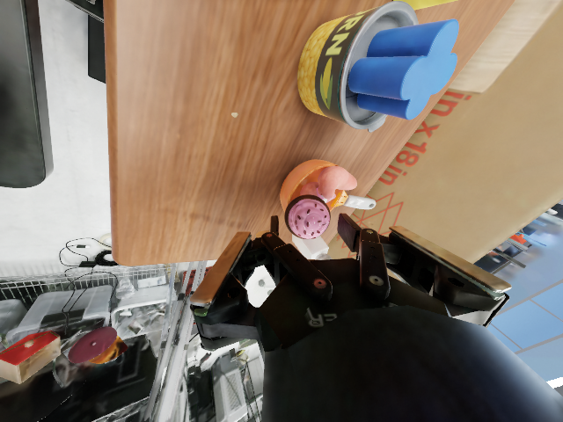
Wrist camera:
(1) What depth would a depth sensor at the camera report for the pink plush @ (333, 177)? A rough figure will do.
Solution: 7 in.
(2) Which is closer to where the photo was taken from, the pink toy cupcake @ (306, 225) or the blue block @ (417, 70)?
Solution: The blue block.
(3) Determine whether pixel (294, 75) is located at a distance greater than 10 in from the camera. (Y/N)
Solution: N.
(4) Work out how far pixel (464, 27) is from the camera's viewpoint. A rough figure will do.
Solution: 7 in.
(5) If I drew a straight line from the pink plush @ (333, 177) to the blue block @ (417, 70), how long would it be? A rough figure will do.
Solution: 4 in.
